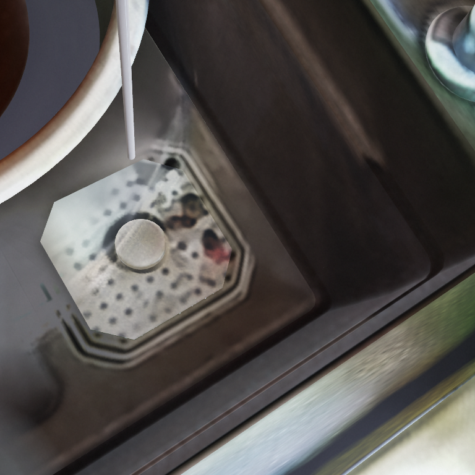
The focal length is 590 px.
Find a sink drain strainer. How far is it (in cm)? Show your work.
Position in the image: (125, 266)
Endpoints: (66, 287), (205, 206)
Size in the image = √((205 - 66)² + (287 - 206)²) = 161 px
Physical size ≈ 10.6 cm
Distance from the camera = focal length × physical size / size in the image = 590 × 10.6 / 161 = 38.8 cm
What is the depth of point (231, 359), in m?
0.38
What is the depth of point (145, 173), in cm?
41.5
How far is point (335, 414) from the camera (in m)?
0.19
